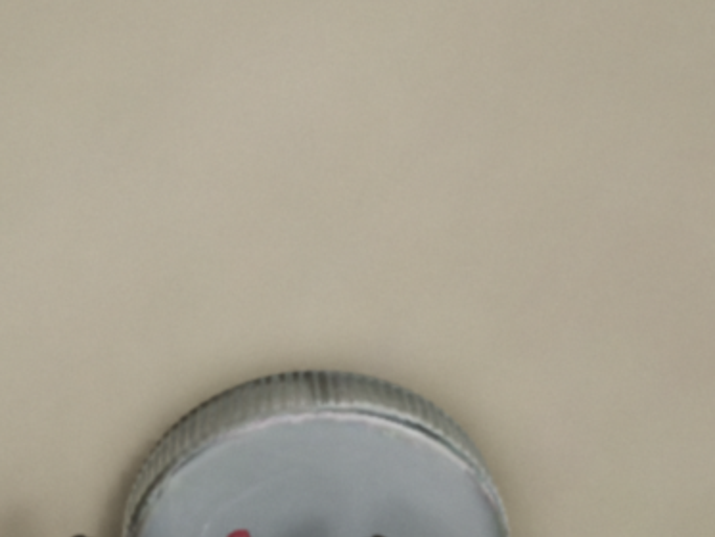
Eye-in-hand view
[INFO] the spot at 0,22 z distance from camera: 122 mm
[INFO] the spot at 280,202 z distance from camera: 134 mm
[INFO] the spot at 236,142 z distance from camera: 130 mm
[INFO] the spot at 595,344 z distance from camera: 147 mm
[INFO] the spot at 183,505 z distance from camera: 138 mm
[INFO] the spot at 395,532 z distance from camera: 143 mm
